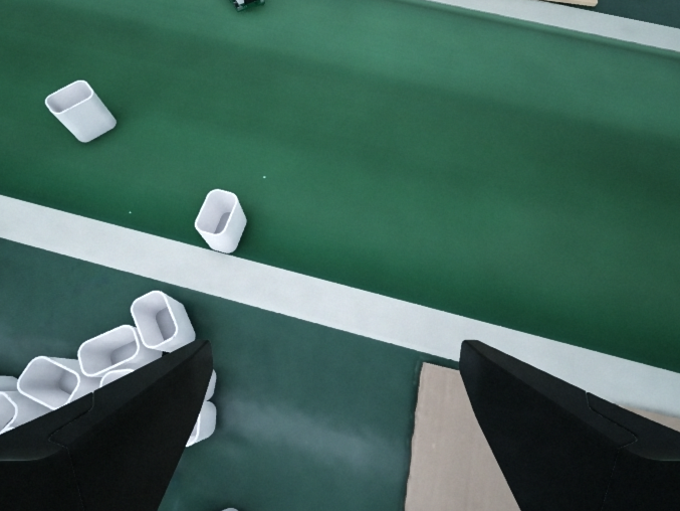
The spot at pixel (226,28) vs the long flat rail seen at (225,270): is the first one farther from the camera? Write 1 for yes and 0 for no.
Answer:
1
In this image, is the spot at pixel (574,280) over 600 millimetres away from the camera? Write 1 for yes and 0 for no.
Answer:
0
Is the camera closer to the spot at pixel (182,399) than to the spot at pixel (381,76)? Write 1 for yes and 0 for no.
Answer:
1
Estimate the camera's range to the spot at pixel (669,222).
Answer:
370 millimetres
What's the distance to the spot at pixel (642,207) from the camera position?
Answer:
374 millimetres
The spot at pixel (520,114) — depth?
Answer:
408 millimetres
